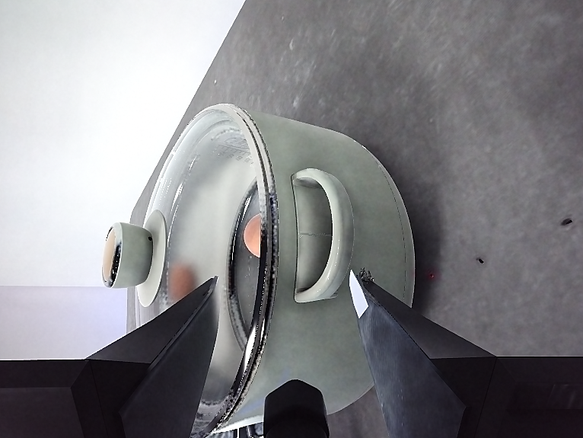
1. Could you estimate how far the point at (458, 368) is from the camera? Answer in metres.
It's roughly 0.068 m from the lens.
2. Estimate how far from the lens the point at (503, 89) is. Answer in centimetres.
Approximately 23.3 cm.
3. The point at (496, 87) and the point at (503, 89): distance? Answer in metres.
roughly 0.005 m
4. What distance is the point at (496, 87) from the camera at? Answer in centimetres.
Looks like 23.7 cm.
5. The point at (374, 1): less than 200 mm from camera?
No
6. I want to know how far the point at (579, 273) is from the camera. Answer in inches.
7.5 in, roughly.
